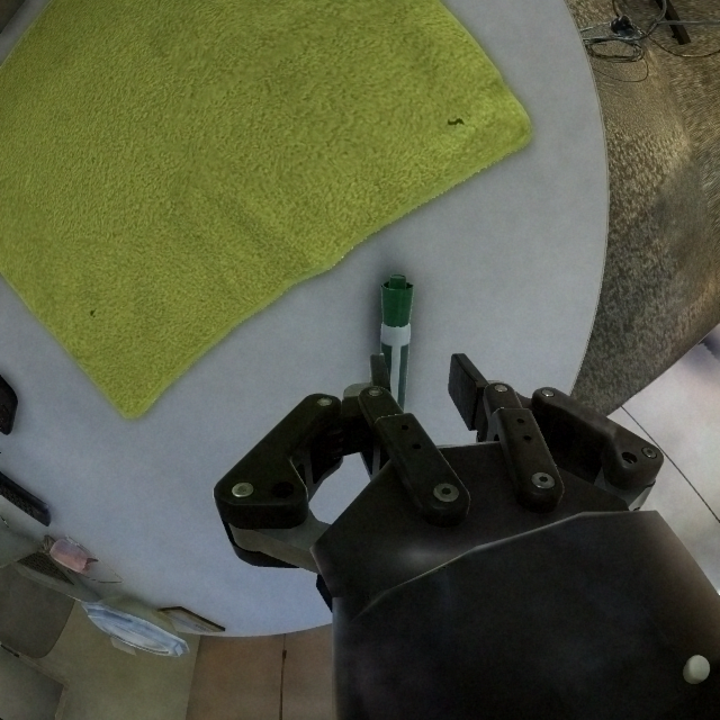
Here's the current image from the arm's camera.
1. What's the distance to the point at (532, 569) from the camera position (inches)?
Approximately 1.4in.
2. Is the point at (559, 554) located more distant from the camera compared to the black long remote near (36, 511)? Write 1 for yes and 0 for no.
0
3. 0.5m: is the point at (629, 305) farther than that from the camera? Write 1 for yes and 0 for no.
1
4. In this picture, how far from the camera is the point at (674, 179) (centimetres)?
Around 76.6cm.
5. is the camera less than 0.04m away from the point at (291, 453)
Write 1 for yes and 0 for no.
0
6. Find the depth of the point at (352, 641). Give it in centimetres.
Roughly 4.2cm from the viewpoint.
